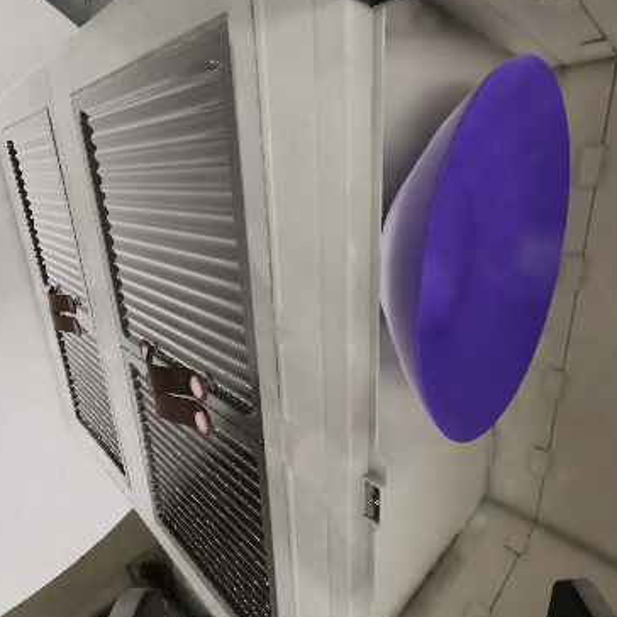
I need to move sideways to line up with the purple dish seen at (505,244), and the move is 11.7 centimeters to the right.
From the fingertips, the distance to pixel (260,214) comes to 12.5 centimeters.
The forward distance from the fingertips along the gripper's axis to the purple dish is 20.7 centimeters.
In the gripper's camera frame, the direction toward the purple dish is up.
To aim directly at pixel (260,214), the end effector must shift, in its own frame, up.
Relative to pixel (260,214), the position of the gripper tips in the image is lower.
